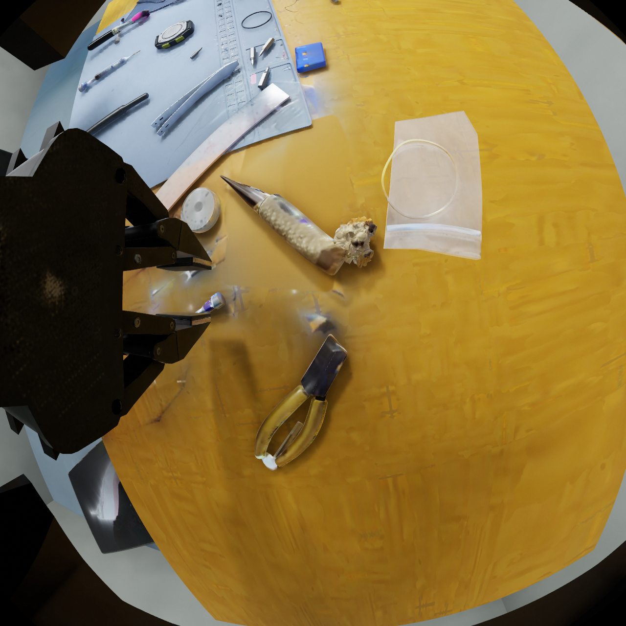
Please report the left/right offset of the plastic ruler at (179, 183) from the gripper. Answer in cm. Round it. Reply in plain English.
Roughly 4 centimeters to the left for the plastic ruler.

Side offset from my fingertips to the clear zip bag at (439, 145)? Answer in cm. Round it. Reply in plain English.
I'd say 17 centimeters to the right.

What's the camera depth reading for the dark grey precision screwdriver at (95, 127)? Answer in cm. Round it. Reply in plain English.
Estimated at 20 centimeters.

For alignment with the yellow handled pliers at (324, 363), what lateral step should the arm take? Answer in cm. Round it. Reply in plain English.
Just about 8 centimeters to the right.

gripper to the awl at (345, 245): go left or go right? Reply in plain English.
I'd say right.

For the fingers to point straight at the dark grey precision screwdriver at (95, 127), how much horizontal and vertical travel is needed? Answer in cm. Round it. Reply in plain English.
16 centimeters to the left and 18 centimeters up should do it.

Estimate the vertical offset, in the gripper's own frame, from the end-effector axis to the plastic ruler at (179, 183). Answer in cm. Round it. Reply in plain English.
The up/down offset of the plastic ruler at (179, 183) from the tool axis, in the gripper's frame, is 9 centimeters up.

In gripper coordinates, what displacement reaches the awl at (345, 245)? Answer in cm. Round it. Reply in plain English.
In gripper coordinates, the offset from the fingertips to the awl at (345, 245) is 9 centimeters to the right, 3 centimeters up and 2 centimeters forward.

